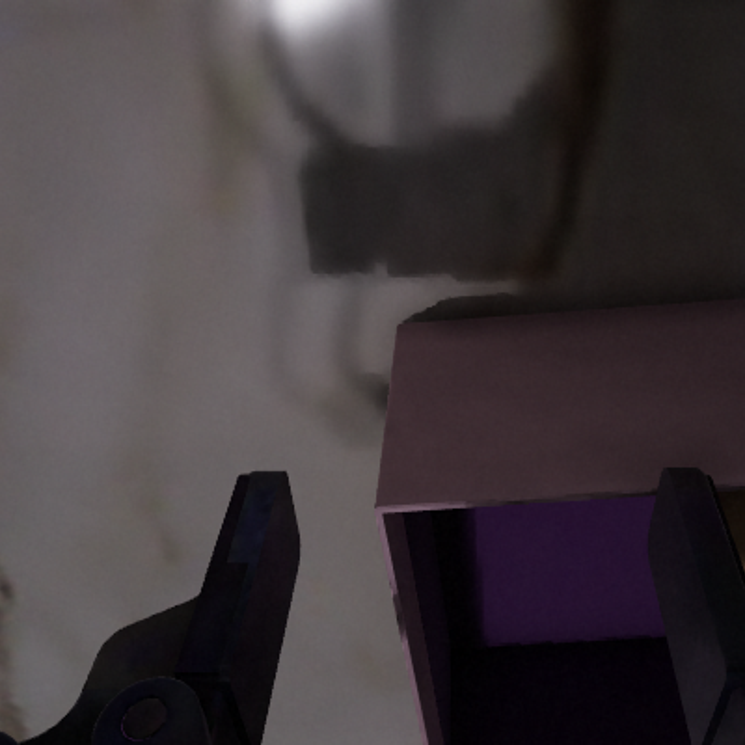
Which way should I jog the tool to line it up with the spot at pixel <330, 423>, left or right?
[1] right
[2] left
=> [2]
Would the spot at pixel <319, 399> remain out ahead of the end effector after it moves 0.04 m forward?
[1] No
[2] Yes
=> [2]
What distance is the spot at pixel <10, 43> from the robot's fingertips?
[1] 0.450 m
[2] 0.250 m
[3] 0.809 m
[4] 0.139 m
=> [4]
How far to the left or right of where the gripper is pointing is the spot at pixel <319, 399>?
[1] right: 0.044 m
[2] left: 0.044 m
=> [2]
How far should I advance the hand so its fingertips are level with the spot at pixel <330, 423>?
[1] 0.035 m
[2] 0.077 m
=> [2]
